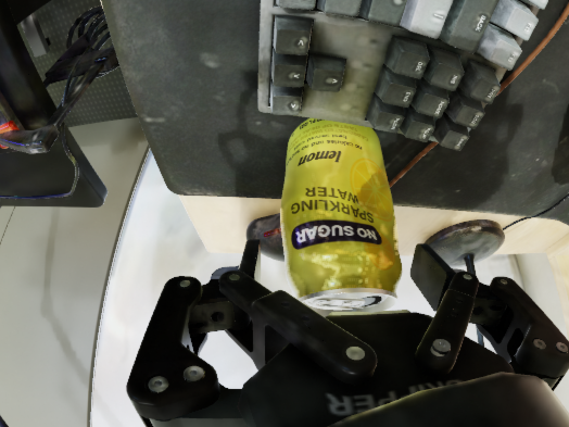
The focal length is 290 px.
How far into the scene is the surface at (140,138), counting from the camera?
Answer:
1003 mm
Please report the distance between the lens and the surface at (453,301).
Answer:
87 mm
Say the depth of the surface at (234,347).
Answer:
626 mm
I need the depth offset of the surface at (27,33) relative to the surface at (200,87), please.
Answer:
444 mm
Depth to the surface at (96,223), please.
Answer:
807 mm
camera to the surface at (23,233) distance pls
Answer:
782 mm
